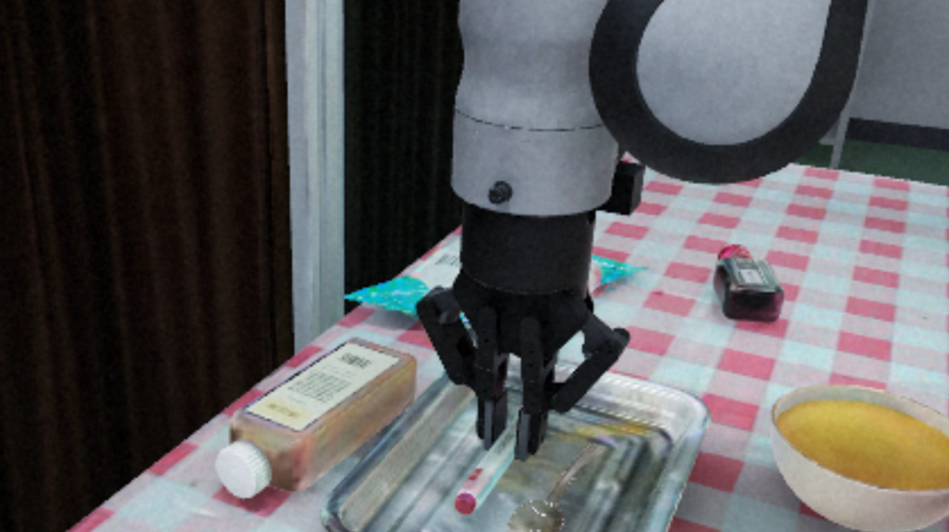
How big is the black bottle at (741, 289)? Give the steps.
True size: about 5.9 cm
Edges: (713, 289), (780, 289)
Apparent size = 780 - 713 = 67 px
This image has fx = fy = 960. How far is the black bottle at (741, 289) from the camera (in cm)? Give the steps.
Distance from the camera = focal length * true size / apparent size = 960 * 5.9 / 67 = 84.5 cm
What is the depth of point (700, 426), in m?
0.63
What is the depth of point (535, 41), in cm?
45.7
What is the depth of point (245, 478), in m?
0.58
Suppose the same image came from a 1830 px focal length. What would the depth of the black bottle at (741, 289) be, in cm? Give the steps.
Distance from the camera = focal length * true size / apparent size = 1830 * 5.9 / 67 = 161.1 cm
